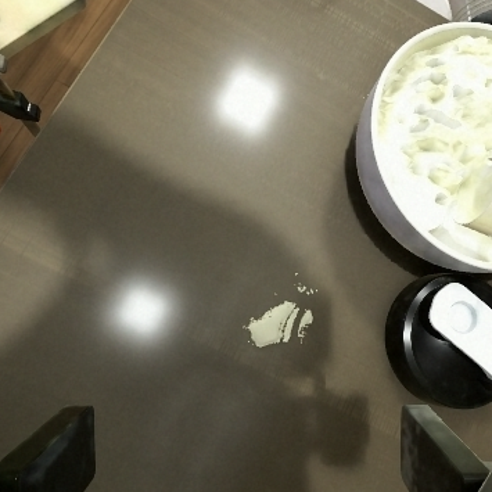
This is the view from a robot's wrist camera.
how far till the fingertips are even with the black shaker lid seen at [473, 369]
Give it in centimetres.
About 13.9 cm, forward only.
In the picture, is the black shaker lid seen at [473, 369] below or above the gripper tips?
The black shaker lid seen at [473, 369] appears above the gripper tips in the picture.
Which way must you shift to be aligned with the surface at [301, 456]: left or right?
Right, as far as I can tell.
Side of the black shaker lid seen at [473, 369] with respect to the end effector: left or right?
Right, as far as I can tell.
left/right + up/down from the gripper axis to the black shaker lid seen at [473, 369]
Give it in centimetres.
The in-plane displacement from the gripper axis to the black shaker lid seen at [473, 369] amounts to 14.1 cm to the right and 2.8 cm down.
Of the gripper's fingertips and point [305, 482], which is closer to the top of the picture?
The gripper's fingertips are nearer the top of the picture than point [305, 482].
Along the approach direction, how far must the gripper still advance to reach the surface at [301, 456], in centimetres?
That'd be 14.2 cm.
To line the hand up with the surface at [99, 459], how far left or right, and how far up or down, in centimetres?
Just 9.6 cm to the left and 7.7 cm down.
